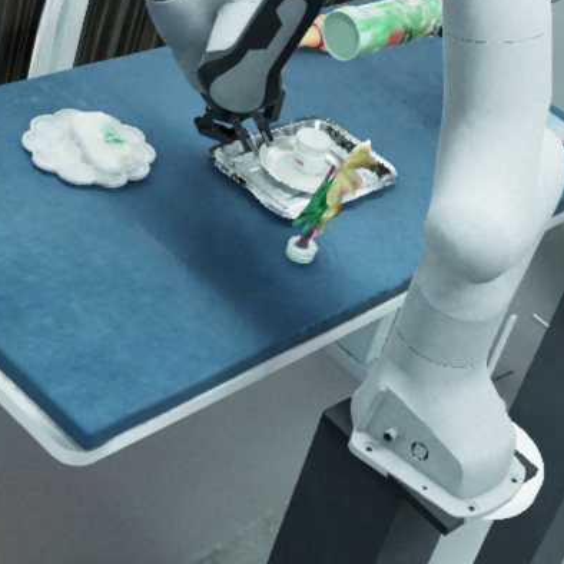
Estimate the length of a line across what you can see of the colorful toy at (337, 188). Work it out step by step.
True span ≈ 19.2 cm
Endpoints: (290, 258), (370, 141)
Span in pixels = √((370 − 290)² + (258 − 141)²) = 142 px
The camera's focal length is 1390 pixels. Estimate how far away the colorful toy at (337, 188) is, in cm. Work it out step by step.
Distance = focal length × true span ÷ span in pixels = 1390 × 19.2 ÷ 142 = 187.9 cm
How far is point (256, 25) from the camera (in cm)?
156.3
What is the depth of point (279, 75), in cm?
163.3
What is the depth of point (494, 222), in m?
1.366
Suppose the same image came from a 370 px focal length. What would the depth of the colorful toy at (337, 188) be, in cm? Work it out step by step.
Distance = focal length × true span ÷ span in pixels = 370 × 19.2 ÷ 142 = 50.0 cm
